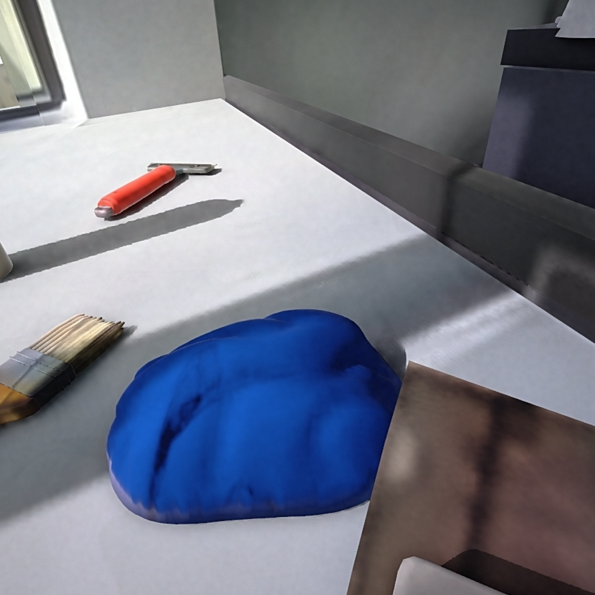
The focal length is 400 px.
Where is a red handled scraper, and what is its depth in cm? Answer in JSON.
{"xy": [159, 174], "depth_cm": 49.1}
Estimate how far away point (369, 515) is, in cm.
6.8
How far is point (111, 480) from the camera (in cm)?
17.0
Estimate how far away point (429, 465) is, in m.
0.07
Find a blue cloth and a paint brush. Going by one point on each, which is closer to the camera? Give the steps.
Blue cloth: pixel (273, 437), depth ≈ 14.3 cm
Paint brush: pixel (19, 384), depth ≈ 21.6 cm
Depths: 14.3 < 21.6
Closer to the camera: blue cloth
